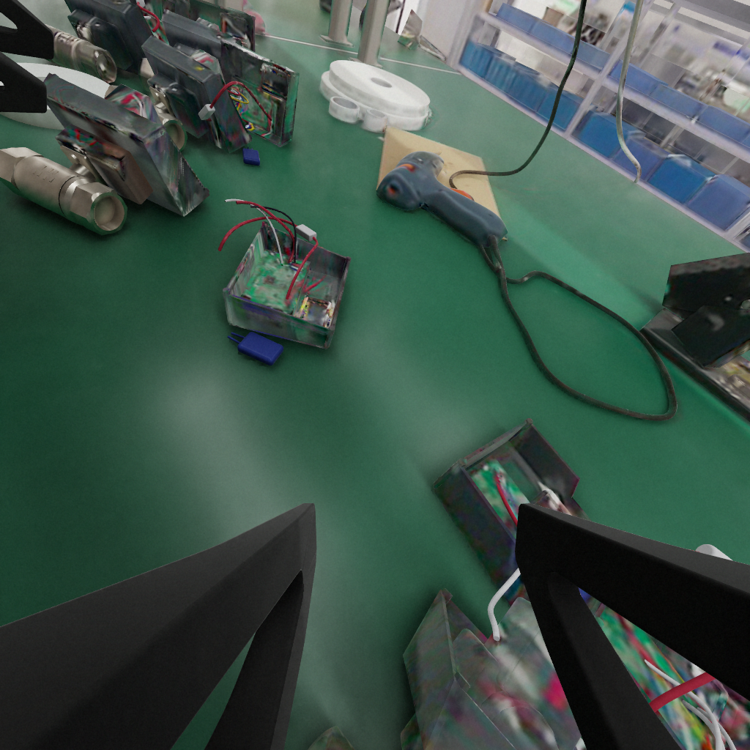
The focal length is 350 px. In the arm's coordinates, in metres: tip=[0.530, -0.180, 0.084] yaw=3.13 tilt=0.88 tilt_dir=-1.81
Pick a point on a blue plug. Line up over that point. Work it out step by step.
Blue plug: pixel (268, 352)
Where the gripper would land: (330, 591)
Error right in the image ~ -0.055 m
Error up in the image ~ 0.137 m
Image right, in the arm's axes = (cos(yaw), sin(yaw)) = (cos(3.13), sin(3.13)) = (-1.000, 0.012)
Image up, in the arm's axes = (-sin(yaw), cos(yaw)) = (-0.012, -1.000)
Move = error right * image right + error up * image up = -0.055 * (-1.000, 0.012) + 0.137 * (-0.012, -1.000) = (0.053, -0.138) m
New position = tip + move = (0.530, -0.180) + (0.053, -0.138) = (0.583, -0.318) m
Length of the move = sqrt(0.053**2 + (-0.138)**2) = 0.148 m
Already lined up (within 0.02 m)? 0.148 >= 0.02, so no
